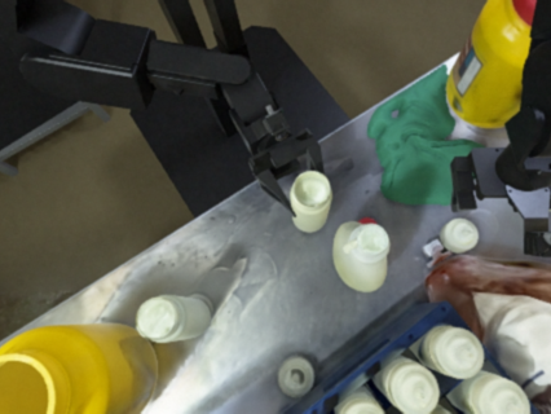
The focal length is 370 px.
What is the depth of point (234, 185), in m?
1.19
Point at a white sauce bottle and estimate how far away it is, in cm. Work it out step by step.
Position in the image: (421, 391)
Edge pixels: (392, 403), (427, 368)
Apparent size = sqrt((427 - 392)^2 + (403 - 368)^2) = 49 px
True size ≈ 5.5 cm
Depth = focal length * true size / apparent size = 370 * 5.5 / 49 = 41.5 cm
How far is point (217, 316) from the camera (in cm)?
59.7
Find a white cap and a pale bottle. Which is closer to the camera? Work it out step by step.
White cap: pixel (459, 234), depth ≈ 58.4 cm
Pale bottle: pixel (313, 201), depth ≈ 50.0 cm
Depths: 50.0 < 58.4
Closer: pale bottle
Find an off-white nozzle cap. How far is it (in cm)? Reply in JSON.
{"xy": [294, 383], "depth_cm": 51.7}
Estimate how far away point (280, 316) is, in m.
0.59
